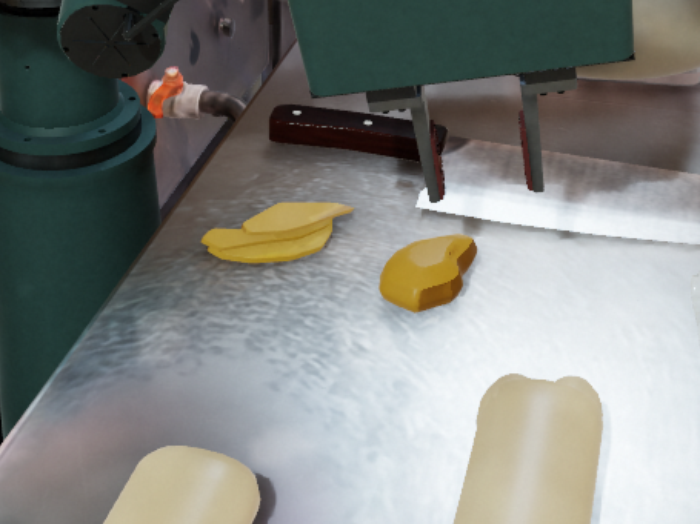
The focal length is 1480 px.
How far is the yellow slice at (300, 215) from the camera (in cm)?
85.3
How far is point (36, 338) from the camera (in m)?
1.28
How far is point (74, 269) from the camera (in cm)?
123.7
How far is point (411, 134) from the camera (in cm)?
91.3
